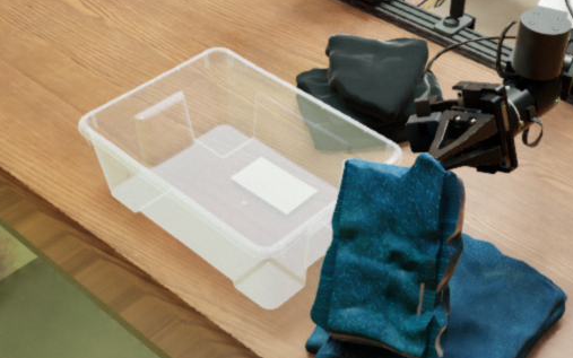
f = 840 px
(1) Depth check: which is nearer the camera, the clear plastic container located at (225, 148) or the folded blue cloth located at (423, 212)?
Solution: The folded blue cloth
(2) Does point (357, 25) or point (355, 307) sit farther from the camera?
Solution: Point (357, 25)
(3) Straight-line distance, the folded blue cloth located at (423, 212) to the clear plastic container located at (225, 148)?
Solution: 54 cm
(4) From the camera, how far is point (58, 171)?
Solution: 133 cm
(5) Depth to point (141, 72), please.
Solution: 153 cm
